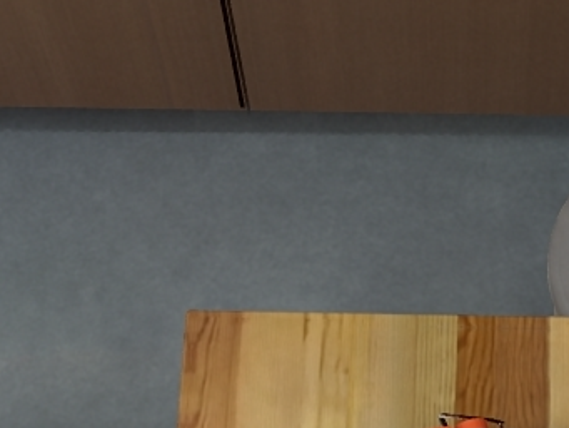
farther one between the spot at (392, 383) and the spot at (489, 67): spot at (489, 67)
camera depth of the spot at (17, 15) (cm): 249
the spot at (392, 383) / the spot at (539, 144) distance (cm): 92
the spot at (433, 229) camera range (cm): 269
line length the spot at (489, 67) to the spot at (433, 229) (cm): 24
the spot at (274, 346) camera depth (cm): 188
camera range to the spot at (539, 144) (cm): 273
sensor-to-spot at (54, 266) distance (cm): 271
